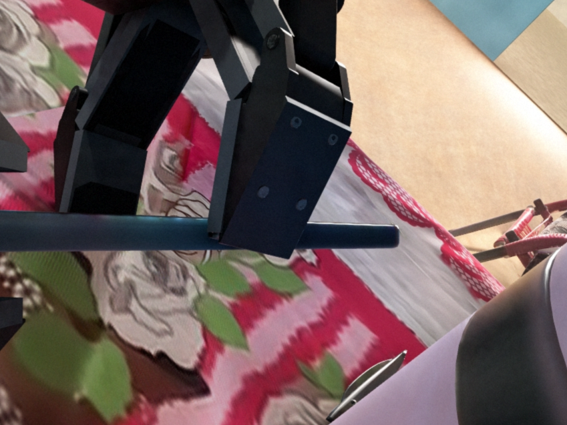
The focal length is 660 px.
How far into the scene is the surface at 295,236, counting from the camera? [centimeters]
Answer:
18.4
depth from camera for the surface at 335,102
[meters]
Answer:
0.177
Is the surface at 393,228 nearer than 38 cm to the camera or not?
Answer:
Yes.
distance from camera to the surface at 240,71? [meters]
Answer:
0.177
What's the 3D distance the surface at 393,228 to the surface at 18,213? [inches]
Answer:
5.3
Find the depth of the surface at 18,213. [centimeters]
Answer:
13.7
